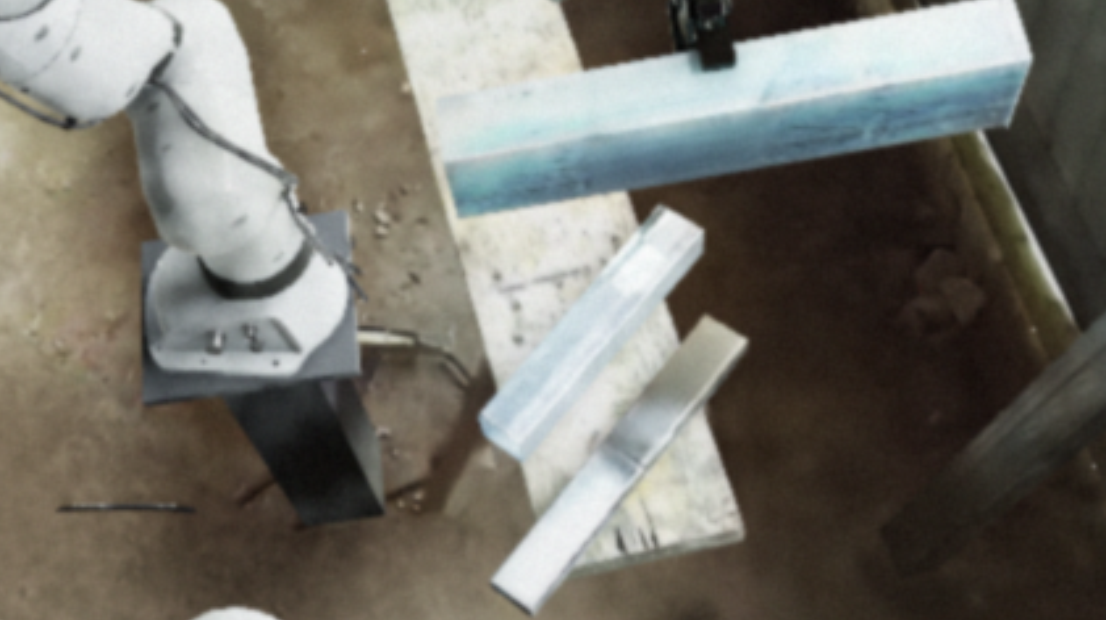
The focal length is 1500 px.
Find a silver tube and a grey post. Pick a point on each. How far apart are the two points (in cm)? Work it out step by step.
Silver tube: at (550, 568), depth ≈ 142.1 cm
Grey post: at (954, 505), depth ≈ 172.1 cm
Offset across the image ≈ 50.5 cm
Depth offset = 172.1 − 142.1 = 30.0 cm
Distance = √(offset across the image² + depth offset²) = √(50.5² + 30.0²) = 58.7 cm
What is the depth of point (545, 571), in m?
1.421
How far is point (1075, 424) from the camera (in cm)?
148.2
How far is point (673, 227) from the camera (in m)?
1.517
